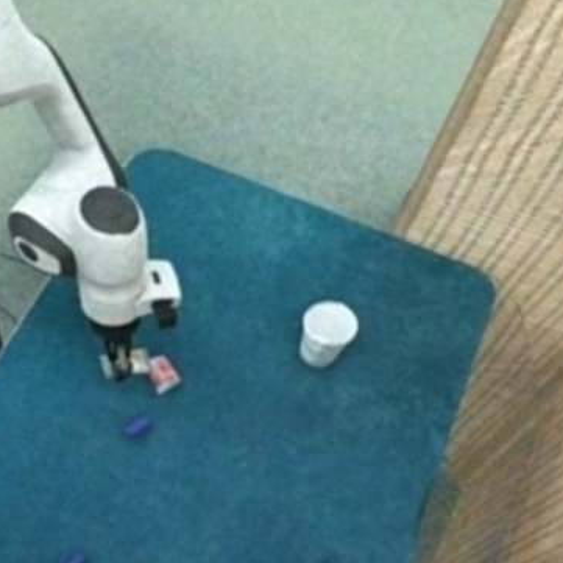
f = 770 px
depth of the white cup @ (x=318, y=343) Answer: 121.4 centimetres
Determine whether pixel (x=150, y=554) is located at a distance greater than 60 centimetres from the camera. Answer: yes
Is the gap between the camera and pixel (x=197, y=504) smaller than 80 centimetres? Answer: no
